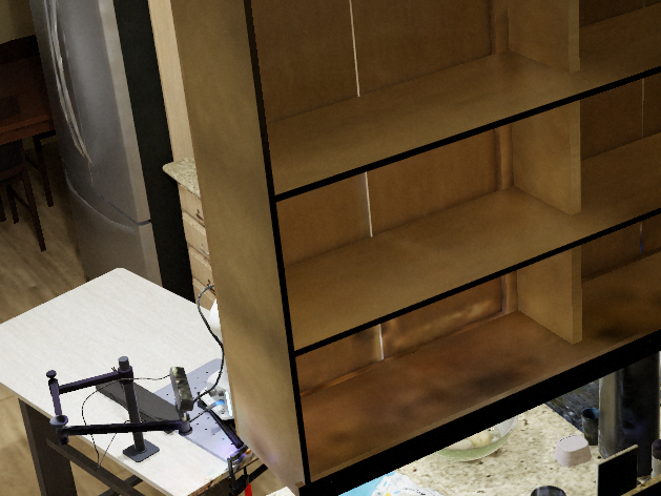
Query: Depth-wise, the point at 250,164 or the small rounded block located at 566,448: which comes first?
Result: point at 250,164
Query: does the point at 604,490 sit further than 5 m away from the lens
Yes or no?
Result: No
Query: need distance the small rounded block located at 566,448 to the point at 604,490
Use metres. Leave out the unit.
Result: 0.35
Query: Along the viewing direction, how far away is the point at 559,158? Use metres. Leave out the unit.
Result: 2.86
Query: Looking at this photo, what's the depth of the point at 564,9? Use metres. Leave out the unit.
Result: 2.69
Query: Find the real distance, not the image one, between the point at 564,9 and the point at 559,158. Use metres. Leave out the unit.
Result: 0.33
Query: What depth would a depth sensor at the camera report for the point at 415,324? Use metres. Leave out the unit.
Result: 3.07
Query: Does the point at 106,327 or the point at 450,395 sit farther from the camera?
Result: point at 106,327
